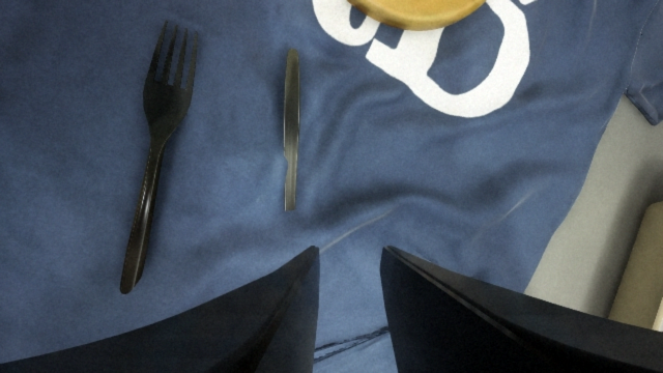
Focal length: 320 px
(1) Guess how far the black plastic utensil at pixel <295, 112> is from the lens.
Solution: 0.189m
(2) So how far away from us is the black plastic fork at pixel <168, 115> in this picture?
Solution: 0.173m
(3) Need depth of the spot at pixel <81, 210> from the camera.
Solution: 0.169m
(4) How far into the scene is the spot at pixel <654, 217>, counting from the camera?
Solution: 0.309m
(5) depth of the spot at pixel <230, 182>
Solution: 0.192m
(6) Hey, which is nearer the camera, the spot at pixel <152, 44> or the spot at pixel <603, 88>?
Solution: The spot at pixel <152, 44>
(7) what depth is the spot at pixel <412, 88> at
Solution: 0.223m
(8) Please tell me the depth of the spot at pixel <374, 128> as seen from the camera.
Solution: 0.216m
